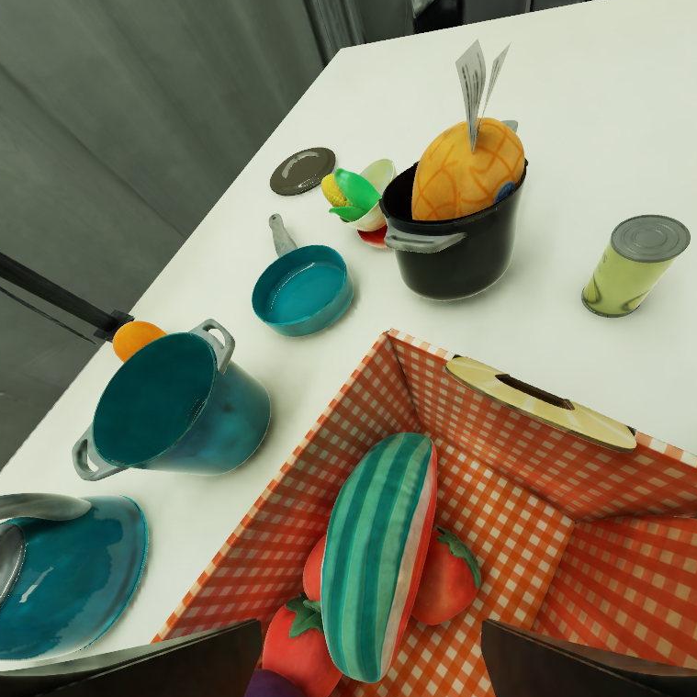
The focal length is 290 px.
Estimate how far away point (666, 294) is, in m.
0.242
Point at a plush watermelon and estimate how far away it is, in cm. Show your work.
Location: (391, 505)
Opposite edges: (325, 544), (424, 564)
Apparent span = sqrt((424 - 325)^2 + (564 - 544)^2) = 101 px
True span: about 5.0 cm
Distance from the camera = focal length * true span / apparent span = 290 * 5.0 / 101 = 14.4 cm
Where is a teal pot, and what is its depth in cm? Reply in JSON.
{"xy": [208, 432], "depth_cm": 22.0}
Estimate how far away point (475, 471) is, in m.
0.214
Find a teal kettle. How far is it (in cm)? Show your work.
Location: (76, 596)
Opposite edges: (22, 493), (46, 659)
Apparent span = sqrt((46 - 22)^2 + (659 - 493)^2) = 168 px
True span: about 12.7 cm
Distance from the camera = focal length * true span / apparent span = 290 * 12.7 / 168 = 21.9 cm
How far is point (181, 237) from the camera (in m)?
0.932
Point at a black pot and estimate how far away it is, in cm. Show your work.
Location: (467, 252)
Opposite edges: (386, 232), (515, 228)
Apparent span = sqrt((515 - 386)^2 + (232 - 228)^2) = 129 px
True span: about 10.3 cm
Distance from the camera = focal length * true span / apparent span = 290 * 10.3 / 129 = 23.2 cm
